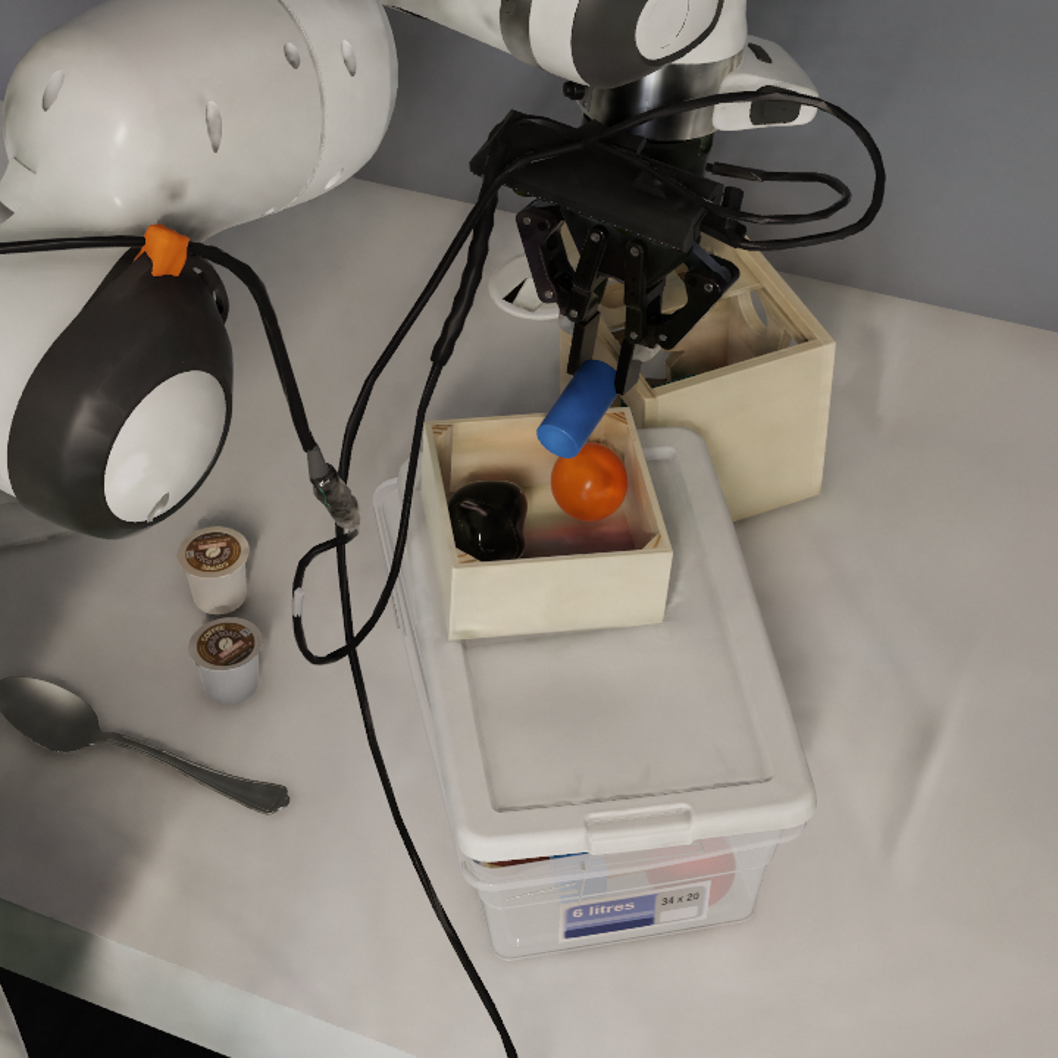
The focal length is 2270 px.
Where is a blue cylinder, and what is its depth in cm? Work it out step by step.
Pixel: (581, 403)
Endpoints: (549, 452), (609, 364)
Size in the image = √((609 - 549)² + (452 - 364)²) = 107 px
Actual size ≈ 6.4 cm
Distance from the camera = focal length · actual size / size in the image = 2270 · 6.4 / 107 = 135.8 cm
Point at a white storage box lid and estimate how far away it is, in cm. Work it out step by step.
Pixel: (563, 725)
Endpoints: (424, 667), (761, 615)
Size in the image = √((761 - 424)² + (667 - 615)²) = 341 px
Actual size ≈ 20.5 cm
Distance from the camera = focal length · actual size / size in the image = 2270 · 20.5 / 341 = 136.5 cm
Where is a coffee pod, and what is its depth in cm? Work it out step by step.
Pixel: (213, 656)
Endpoints: (215, 620), (248, 698)
Size in the image = √((248 - 215)² + (698 - 620)²) = 85 px
Actual size ≈ 5.7 cm
Distance from the camera = focal length · actual size / size in the image = 2270 · 5.7 / 85 = 152.2 cm
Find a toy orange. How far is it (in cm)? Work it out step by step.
Pixel: (584, 495)
Endpoints: (555, 502), (624, 464)
Size in the image = √((624 - 555)² + (502 - 464)²) = 79 px
Actual size ≈ 4.9 cm
Distance from the camera = focal length · actual size / size in the image = 2270 · 4.9 / 79 = 140.8 cm
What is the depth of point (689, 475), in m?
1.462
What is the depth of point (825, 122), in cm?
167.9
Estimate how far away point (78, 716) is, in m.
1.527
